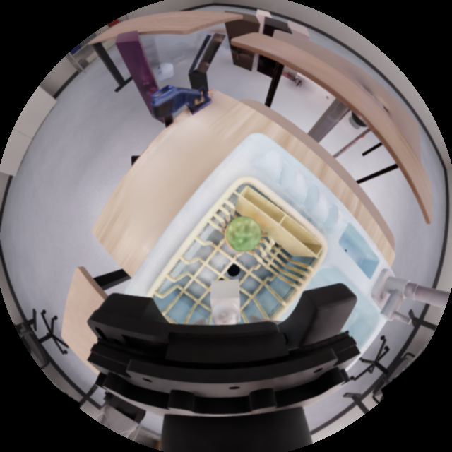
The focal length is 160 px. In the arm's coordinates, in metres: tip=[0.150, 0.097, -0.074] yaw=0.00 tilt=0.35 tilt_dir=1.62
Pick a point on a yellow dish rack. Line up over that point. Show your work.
Yellow dish rack: at (306, 234)
Spot straight below the gripper: (227, 317)
Gap right in the image ≈ 0.090 m
Gap up in the image ≈ 0.081 m
Image right, in the arm's axes = (cos(yaw), sin(yaw)) = (cos(0.00), sin(0.00)) = (1.000, 0.000)
Image up, in the arm's axes = (-sin(yaw), cos(yaw)) = (0.000, 1.000)
Move = gap right × image right + gap up × image up = 0.090 × (1.000, 0.000) + 0.081 × (0.000, 1.000) = (0.090, 0.081) m
New position = tip + move = (0.150, 0.097) + (0.090, 0.081) = (0.240, 0.178) m
Distance to move = √(0.090² + 0.081²) = 0.121 m
Lined up already (within 0.02 m)? 0.121 ≥ 0.02, so no
